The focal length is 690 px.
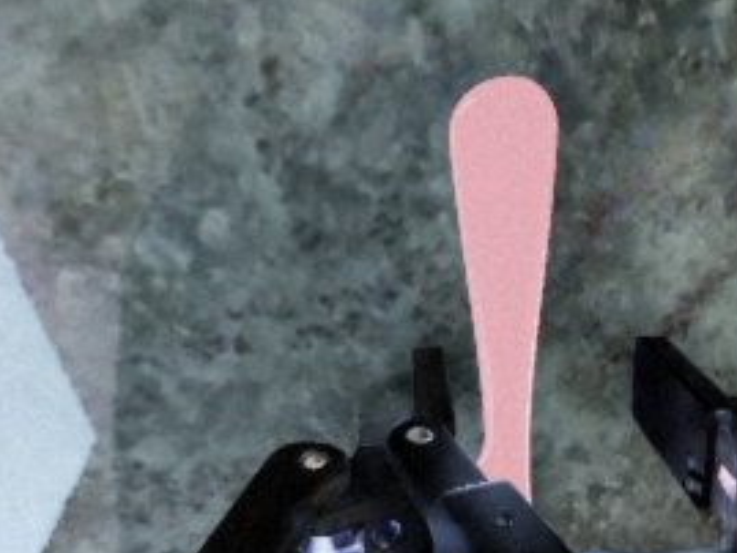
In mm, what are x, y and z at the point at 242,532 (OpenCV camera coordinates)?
(-18, 37, 100)

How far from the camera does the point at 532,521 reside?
9.2 cm

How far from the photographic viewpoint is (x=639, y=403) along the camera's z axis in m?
0.160

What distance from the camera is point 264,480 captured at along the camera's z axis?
0.366ft

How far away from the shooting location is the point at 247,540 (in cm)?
9.8

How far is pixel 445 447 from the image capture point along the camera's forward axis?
0.386ft

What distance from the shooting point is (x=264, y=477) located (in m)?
0.112

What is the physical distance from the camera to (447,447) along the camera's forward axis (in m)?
0.118

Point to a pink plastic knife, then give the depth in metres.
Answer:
[502,203], 0.145 metres

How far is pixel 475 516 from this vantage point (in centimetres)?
9.4
